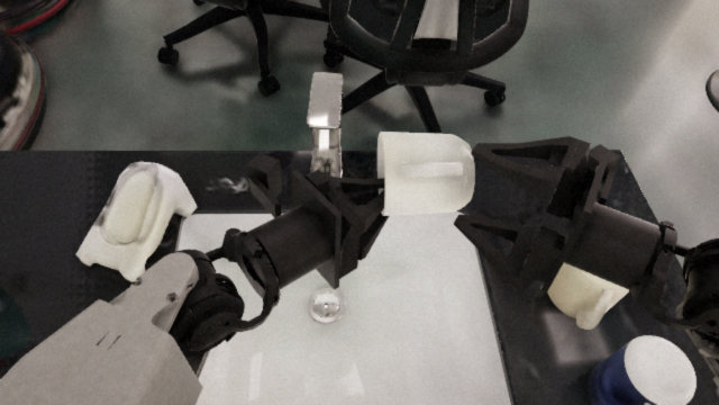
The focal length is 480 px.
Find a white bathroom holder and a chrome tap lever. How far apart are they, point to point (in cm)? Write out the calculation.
White bathroom holder: at (153, 231), depth ≈ 61.6 cm
Chrome tap lever: at (326, 116), depth ≈ 57.4 cm
Gap in the image plane ≈ 26.7 cm
Depth gap = 61.6 - 57.4 = 4.2 cm
Distance = √(gap in the image plane² + depth gap²) = √(26.7² + 4.2²) = 27.0 cm
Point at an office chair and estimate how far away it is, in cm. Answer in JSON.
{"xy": [270, 82], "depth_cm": 159.0}
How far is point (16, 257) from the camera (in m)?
0.63
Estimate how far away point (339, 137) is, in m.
0.64
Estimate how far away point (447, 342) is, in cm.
70.5
